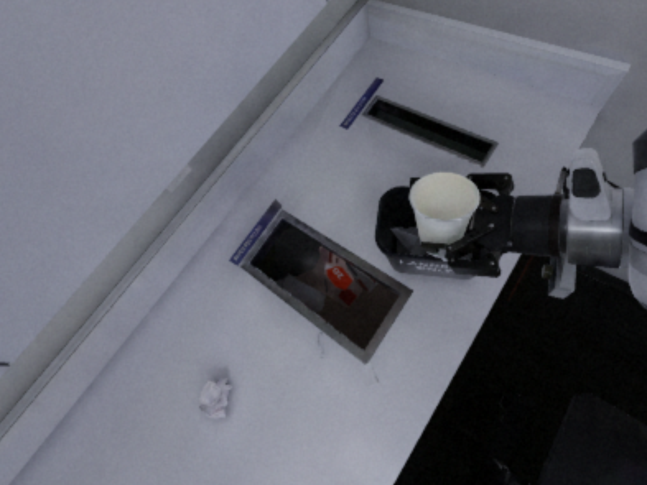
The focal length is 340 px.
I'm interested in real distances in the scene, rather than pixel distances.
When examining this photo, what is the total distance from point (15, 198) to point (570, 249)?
483 mm

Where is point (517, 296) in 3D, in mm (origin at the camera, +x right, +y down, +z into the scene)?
(795, 214, 1392)

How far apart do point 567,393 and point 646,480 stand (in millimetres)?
821

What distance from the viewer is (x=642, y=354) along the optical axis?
123.0 centimetres

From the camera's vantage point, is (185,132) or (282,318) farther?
(282,318)

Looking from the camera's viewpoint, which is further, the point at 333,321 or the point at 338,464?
the point at 333,321

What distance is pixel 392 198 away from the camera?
597mm

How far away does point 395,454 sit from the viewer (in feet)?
1.95

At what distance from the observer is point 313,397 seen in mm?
654

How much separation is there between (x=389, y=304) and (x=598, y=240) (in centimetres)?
72.9

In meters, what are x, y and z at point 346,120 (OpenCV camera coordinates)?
(0.060, -0.311, 0.844)

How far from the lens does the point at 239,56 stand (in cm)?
28.9

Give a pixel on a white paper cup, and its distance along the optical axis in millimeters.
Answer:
(432, 207), 515 millimeters

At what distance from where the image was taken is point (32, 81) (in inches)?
7.61

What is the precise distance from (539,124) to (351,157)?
0.42 m

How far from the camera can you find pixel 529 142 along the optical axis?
710 millimetres

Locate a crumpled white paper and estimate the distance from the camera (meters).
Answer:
[219, 393], 0.675 meters

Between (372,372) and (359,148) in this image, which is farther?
(359,148)

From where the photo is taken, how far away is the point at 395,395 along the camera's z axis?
62.1 centimetres
